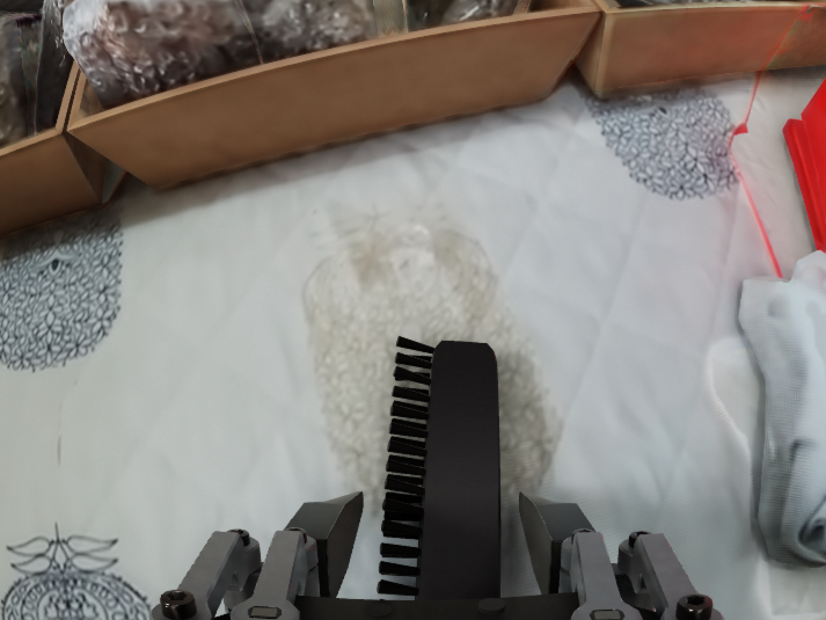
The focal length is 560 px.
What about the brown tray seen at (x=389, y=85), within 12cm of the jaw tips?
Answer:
no
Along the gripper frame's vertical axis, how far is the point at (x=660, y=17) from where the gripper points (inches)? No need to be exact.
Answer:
up 8in
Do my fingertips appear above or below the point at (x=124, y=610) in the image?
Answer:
above
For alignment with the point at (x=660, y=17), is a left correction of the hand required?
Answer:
no
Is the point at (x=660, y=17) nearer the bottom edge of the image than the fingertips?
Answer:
no
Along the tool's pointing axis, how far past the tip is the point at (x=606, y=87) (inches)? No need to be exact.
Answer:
approx. 4in
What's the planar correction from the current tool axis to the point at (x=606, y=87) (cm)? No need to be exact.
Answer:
right 9cm, then up 19cm
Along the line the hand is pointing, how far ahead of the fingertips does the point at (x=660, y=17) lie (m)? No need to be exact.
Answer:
approx. 0.04m
